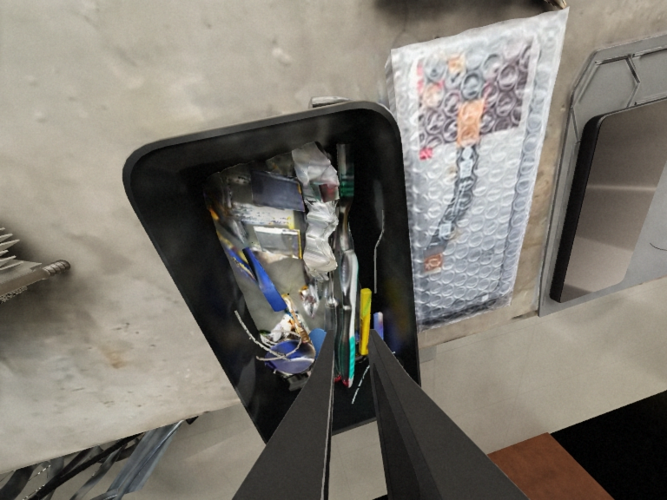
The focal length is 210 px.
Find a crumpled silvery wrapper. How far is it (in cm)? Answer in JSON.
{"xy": [322, 181], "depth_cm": 11.0}
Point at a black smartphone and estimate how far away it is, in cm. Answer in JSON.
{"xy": [639, 145], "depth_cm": 15.3}
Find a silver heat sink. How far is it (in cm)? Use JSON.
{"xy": [20, 269], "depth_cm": 10.6}
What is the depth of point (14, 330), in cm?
12.9
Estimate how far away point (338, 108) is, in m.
0.077
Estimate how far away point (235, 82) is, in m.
0.107
